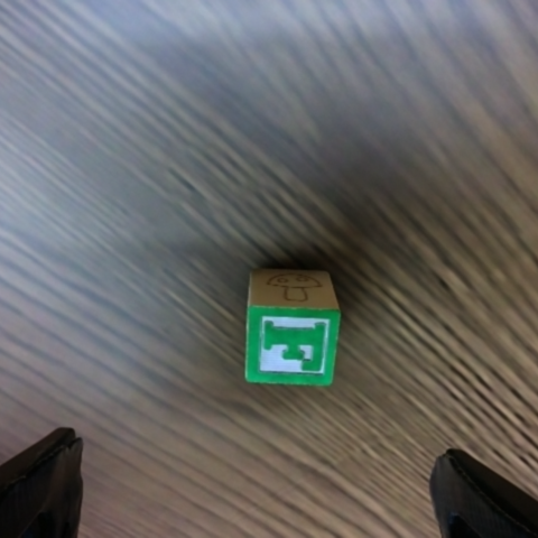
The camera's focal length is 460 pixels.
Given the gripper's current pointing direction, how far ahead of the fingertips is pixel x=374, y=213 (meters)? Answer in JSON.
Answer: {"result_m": 0.087}
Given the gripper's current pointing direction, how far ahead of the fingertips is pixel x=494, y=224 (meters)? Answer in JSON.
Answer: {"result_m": 0.087}
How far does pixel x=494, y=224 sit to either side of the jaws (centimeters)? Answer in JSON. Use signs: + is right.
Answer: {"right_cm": 8.2}
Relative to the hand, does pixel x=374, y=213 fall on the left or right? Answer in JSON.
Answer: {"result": "right"}
